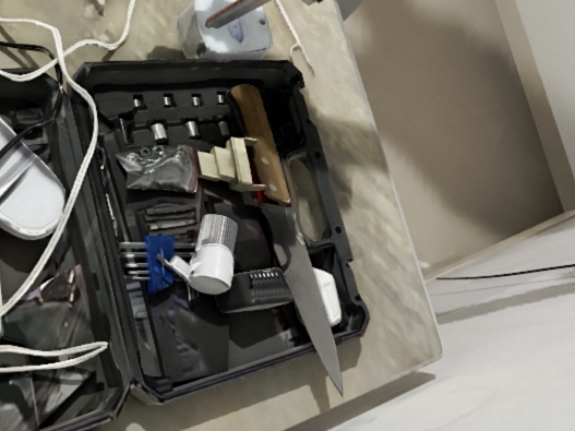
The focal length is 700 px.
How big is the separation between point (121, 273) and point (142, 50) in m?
0.247

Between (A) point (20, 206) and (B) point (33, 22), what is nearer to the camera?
(A) point (20, 206)

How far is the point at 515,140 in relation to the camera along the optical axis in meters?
2.386

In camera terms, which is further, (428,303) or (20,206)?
(428,303)

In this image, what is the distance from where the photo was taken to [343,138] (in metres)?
0.839

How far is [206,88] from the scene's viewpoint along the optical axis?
734mm

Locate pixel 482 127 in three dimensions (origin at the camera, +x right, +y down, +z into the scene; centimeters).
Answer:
(63.7, -28.8, 230.9)

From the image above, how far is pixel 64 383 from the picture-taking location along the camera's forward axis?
58.0 cm

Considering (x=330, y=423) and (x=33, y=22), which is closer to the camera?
(x=33, y=22)

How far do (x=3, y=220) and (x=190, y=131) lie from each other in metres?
0.217

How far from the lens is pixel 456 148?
7.268ft

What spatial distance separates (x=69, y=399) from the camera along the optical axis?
59.2 centimetres

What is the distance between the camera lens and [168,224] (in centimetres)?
66.5

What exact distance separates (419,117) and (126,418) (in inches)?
66.99

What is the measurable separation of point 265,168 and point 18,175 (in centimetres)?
24.5

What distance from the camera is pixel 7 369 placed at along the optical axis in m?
0.546

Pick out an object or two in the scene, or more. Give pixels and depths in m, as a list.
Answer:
- kitchen knife (292, 261): 0.706 m
- black flat block (255, 294): 0.654 m

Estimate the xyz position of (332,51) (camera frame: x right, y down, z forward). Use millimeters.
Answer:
(55, -200, 862)
